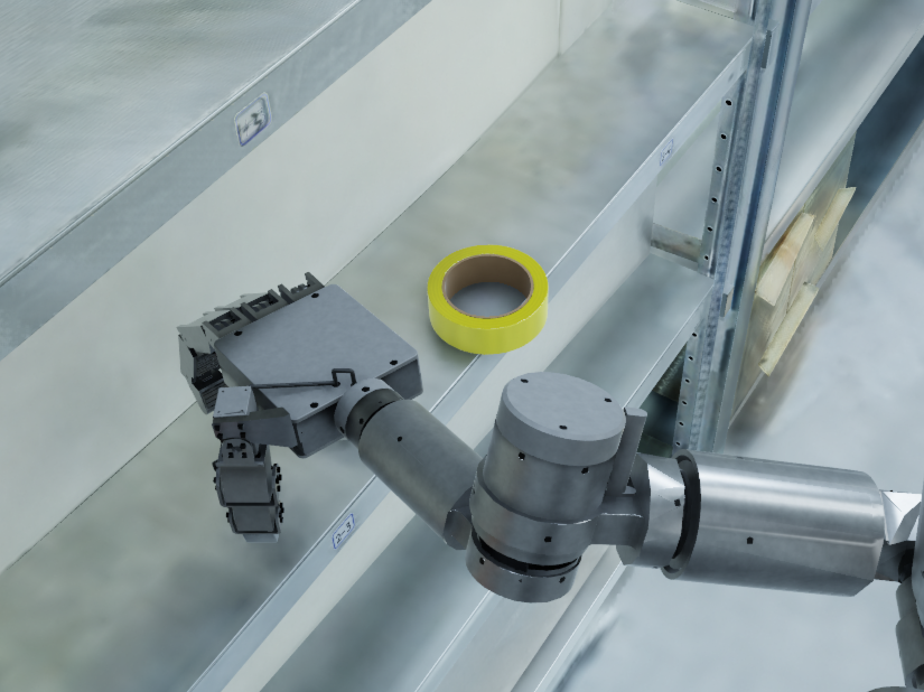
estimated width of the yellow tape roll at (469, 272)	10.3cm.
